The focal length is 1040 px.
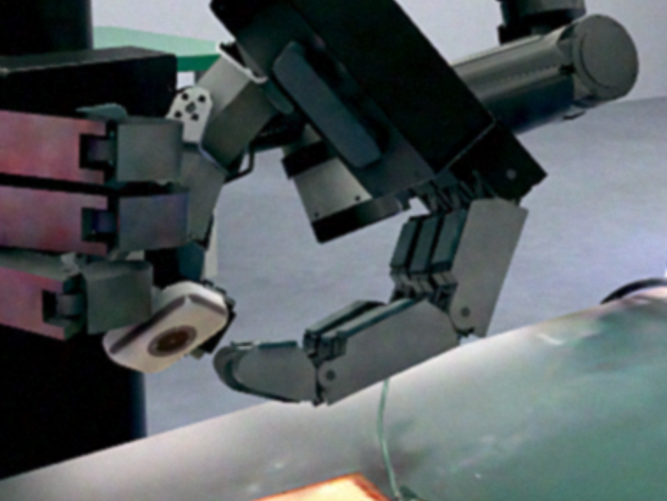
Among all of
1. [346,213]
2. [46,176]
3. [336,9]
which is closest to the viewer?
[336,9]

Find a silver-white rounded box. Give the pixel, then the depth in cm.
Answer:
[176,333], 47.7 cm

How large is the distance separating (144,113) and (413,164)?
217 millimetres

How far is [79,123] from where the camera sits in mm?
431

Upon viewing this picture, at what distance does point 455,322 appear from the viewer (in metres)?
0.406

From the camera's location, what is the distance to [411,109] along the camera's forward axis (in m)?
0.400

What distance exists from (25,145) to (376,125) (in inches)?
5.82

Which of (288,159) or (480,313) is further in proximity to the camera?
(288,159)

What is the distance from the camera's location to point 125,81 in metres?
0.559

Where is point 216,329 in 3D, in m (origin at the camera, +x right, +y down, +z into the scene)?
(-0.055, 0.037, 0.491)

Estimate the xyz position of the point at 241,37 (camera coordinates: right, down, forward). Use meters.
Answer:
(-0.043, -0.099, 0.478)

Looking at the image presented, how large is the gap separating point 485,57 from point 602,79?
0.402 feet

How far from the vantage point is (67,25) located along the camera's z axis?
2.431 feet

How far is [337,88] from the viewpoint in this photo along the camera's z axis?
41.9 centimetres

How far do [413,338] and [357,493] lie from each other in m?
0.162

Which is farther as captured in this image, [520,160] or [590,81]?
[590,81]

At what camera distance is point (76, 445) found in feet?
2.590

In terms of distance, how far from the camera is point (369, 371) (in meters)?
0.398
